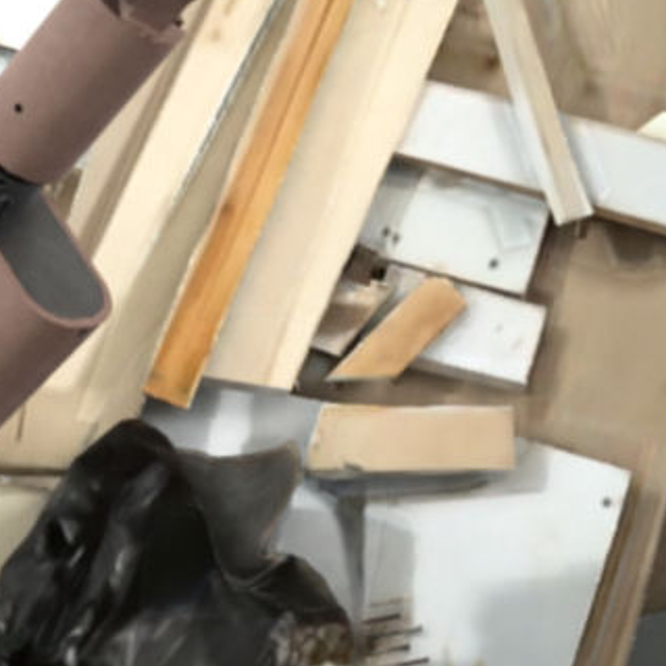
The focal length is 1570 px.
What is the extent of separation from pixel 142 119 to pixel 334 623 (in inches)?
13.17

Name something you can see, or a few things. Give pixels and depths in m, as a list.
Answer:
- black plastic bag [105,571]: 0.887 m
- white offcut [498,346]: 0.965 m

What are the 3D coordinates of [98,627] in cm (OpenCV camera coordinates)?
(-13.0, 16.3, 88.8)

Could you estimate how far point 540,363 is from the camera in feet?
3.214

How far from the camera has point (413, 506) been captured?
0.946m

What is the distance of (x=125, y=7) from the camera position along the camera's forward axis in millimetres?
544

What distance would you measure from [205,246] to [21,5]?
0.239m

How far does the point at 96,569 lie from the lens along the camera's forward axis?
35.04 inches

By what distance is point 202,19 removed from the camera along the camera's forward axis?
998 mm

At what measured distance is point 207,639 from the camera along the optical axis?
0.910m

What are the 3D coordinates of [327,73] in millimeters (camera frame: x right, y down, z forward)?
(-3, -164, 980)

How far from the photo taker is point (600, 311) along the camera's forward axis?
98.5 centimetres

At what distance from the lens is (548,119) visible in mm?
969

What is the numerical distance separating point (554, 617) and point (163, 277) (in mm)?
306

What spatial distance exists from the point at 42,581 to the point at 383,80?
1.214 ft
